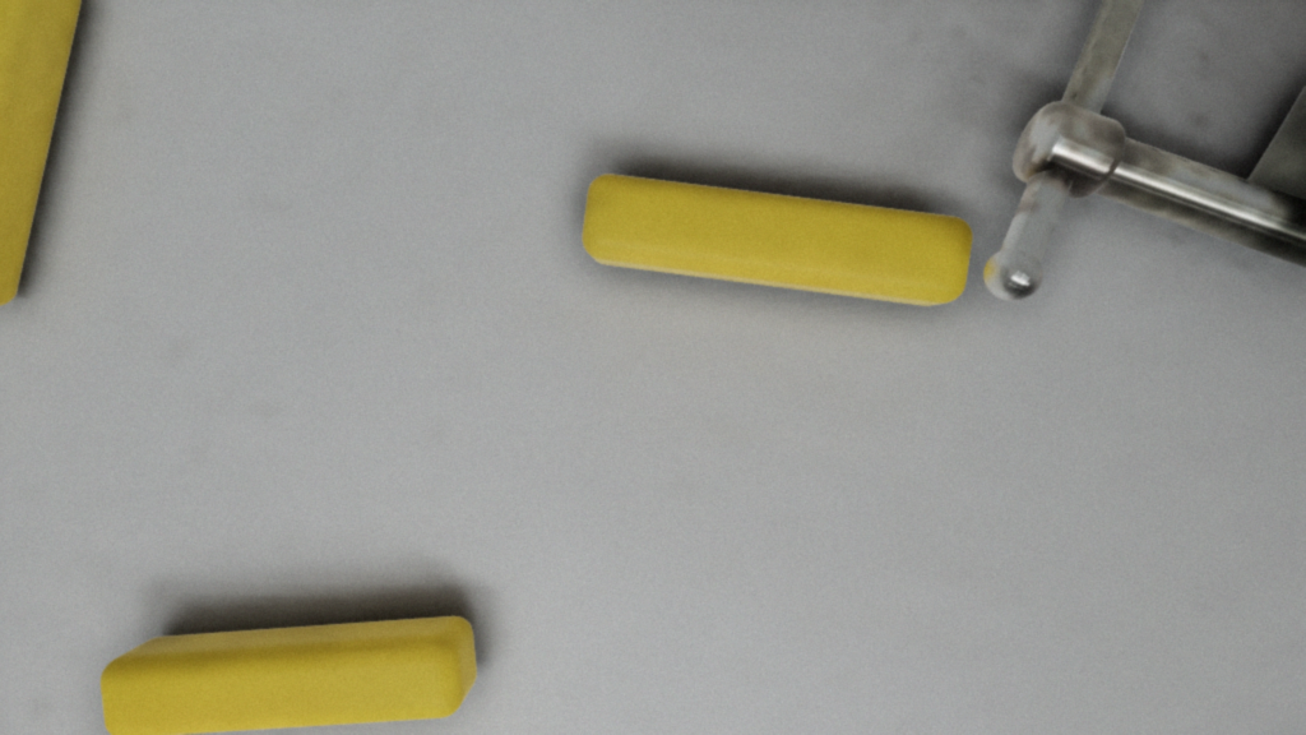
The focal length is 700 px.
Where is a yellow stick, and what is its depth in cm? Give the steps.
Location: (909, 239)
Edges: (584, 216), (969, 264)
Size in pixels = √((969 − 584)² + (264 − 216)²) = 388 px
Physical size ≈ 5.1 cm
Distance from the camera = focal length × physical size ÷ size in pixels = 700 × 5.1 ÷ 388 = 9.2 cm
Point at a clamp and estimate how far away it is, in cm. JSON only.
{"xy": [1268, 220], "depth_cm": 8.4}
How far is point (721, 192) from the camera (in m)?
0.10
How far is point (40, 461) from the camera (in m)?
0.11
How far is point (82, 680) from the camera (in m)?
0.11
